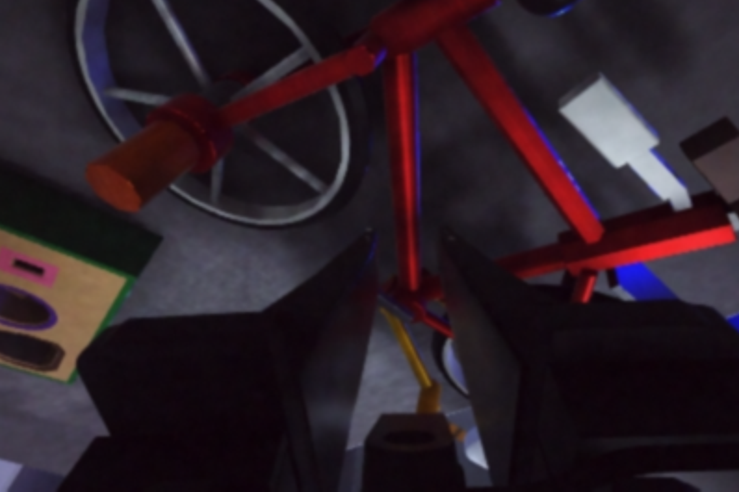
How far should the end effector advance along its axis to be level with the surface at (86,307)? 2.5cm
How far should the end effector advance along its axis to be level with the surface at (54,221)? 2.4cm
How far should the end effector advance along its axis to be level with the surface at (491,221)? 4.1cm
Please give the horizontal and the vertical move that line up the jaws with the surface at (86,307). left by 14.1cm, down by 4.7cm
